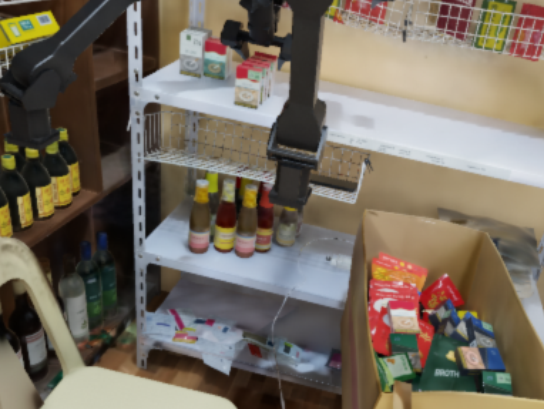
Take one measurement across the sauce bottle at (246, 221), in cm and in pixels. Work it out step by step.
True span ≈ 21.8 cm
Opposite edges: (243, 257), (251, 183)
Apparent span = sqrt((251 - 243)^2 + (257 - 183)^2) = 74 px
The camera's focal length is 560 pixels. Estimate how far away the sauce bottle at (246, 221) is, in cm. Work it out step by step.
Distance from the camera = focal length * true span / apparent span = 560 * 21.8 / 74 = 165.0 cm
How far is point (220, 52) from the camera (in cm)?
141.8
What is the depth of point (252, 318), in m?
1.846
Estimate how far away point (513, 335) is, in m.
1.096
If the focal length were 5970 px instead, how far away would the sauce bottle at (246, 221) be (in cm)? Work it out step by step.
Distance from the camera = focal length * true span / apparent span = 5970 * 21.8 / 74 = 1758.7 cm
